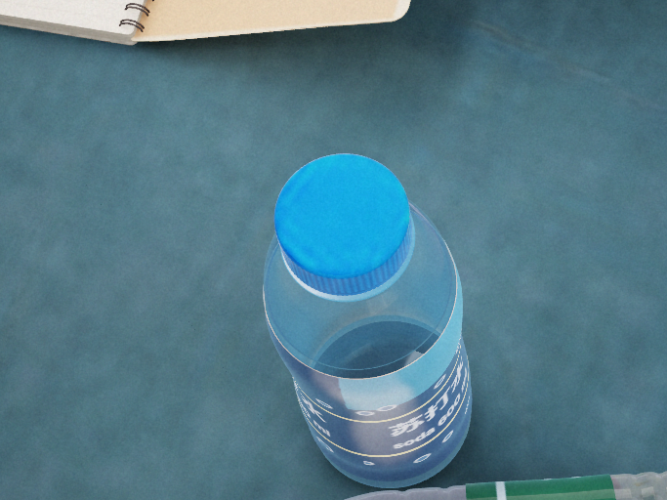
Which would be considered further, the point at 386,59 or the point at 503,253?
the point at 386,59

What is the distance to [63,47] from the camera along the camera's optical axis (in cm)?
74.7

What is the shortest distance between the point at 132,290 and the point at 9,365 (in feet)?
0.207

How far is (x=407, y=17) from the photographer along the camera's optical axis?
0.733 metres

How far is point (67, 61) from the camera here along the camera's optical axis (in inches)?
29.29

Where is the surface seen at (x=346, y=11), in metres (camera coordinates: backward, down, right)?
(-0.674, -0.103, 0.005)

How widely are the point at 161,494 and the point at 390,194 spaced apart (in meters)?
0.241

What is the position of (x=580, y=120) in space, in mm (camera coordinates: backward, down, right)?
(-703, -58, 112)

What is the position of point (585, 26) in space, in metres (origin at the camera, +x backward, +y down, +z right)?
(-0.721, -0.103, 0.117)

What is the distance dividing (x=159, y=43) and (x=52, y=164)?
78 millimetres

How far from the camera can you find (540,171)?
69.5cm

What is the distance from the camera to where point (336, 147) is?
711mm

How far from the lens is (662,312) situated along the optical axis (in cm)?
66.4

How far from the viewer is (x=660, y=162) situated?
691mm

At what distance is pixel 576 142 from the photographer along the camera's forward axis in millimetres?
699

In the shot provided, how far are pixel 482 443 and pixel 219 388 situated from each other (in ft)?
0.380

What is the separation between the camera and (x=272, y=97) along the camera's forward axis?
724 mm

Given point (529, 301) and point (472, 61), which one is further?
point (472, 61)

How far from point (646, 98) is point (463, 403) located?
18.8 centimetres

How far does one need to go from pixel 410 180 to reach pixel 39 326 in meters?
0.178
